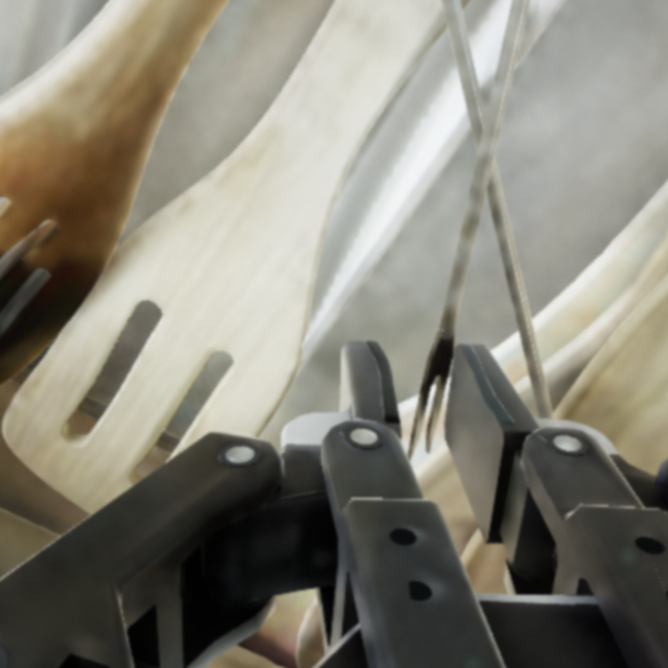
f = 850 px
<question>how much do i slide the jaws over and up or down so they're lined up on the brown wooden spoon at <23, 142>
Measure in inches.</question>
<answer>3.2 inches left, 1.8 inches up</answer>
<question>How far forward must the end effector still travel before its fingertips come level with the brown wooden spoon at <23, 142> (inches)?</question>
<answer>0.8 inches</answer>
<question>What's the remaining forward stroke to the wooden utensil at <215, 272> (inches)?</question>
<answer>1.3 inches</answer>
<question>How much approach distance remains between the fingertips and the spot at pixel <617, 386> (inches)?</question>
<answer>0.2 inches</answer>
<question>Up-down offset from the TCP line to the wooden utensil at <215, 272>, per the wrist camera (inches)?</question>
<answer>0.5 inches up</answer>
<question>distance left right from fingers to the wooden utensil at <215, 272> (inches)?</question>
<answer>1.6 inches left</answer>
